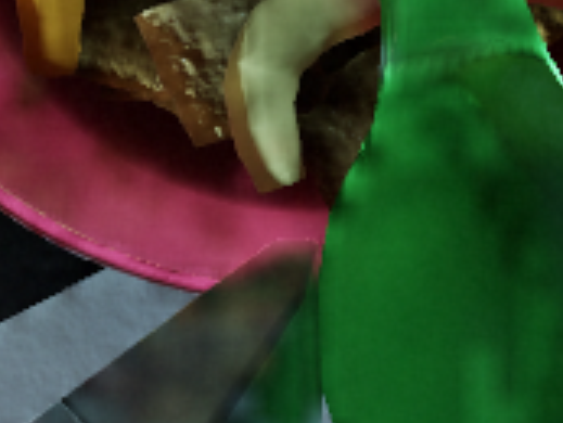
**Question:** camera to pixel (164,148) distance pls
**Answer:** approximately 0.179 m

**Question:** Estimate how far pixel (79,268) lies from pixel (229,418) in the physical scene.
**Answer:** approximately 0.114 m

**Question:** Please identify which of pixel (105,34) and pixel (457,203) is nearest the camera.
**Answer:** pixel (457,203)

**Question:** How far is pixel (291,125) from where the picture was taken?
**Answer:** approximately 0.156 m

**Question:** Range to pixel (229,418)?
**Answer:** approximately 0.076 m

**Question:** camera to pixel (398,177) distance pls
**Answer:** approximately 0.109 m

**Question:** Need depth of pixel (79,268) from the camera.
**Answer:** approximately 0.188 m

